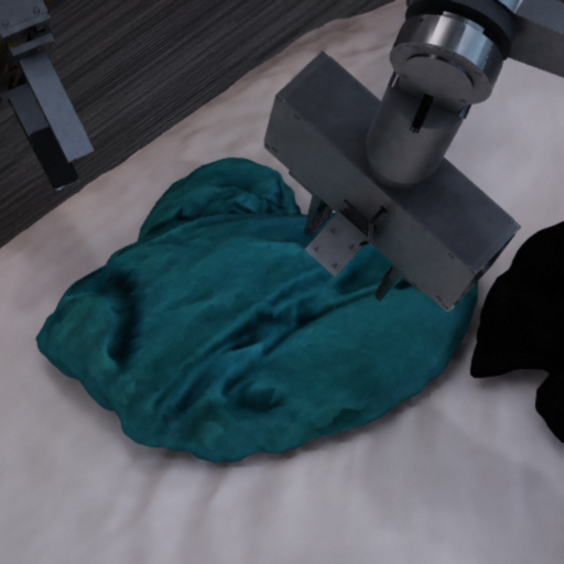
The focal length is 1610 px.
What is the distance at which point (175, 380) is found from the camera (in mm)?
1268

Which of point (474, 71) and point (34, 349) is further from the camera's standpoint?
point (34, 349)

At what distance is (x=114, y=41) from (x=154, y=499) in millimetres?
1690

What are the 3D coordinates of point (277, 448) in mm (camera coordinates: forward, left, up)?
(1236, 4, -128)

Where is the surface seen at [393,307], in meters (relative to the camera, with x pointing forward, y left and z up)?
(1.267, -0.088, -0.020)

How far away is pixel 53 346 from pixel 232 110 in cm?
33.1

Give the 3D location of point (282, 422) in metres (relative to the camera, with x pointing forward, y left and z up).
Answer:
(1.239, 0.000, -0.108)

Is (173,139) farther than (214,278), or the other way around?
(173,139)

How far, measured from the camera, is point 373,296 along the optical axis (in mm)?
1282

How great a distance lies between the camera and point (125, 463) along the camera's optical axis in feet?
4.282

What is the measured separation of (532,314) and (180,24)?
5.610 ft

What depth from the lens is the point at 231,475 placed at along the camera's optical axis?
49.33 inches

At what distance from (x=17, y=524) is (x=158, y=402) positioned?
158 mm

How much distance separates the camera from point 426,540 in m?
1.139

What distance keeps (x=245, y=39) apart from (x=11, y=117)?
1.418 ft

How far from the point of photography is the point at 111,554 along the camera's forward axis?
49.00 inches

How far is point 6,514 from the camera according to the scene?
131.1 cm

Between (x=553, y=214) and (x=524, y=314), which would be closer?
(x=524, y=314)

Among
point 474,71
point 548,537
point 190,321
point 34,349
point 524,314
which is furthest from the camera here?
point 34,349

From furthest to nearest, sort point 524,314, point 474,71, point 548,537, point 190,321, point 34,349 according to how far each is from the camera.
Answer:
1. point 34,349
2. point 190,321
3. point 524,314
4. point 548,537
5. point 474,71

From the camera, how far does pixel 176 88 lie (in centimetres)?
268.7

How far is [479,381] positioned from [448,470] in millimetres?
88

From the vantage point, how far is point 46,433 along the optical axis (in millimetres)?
1356
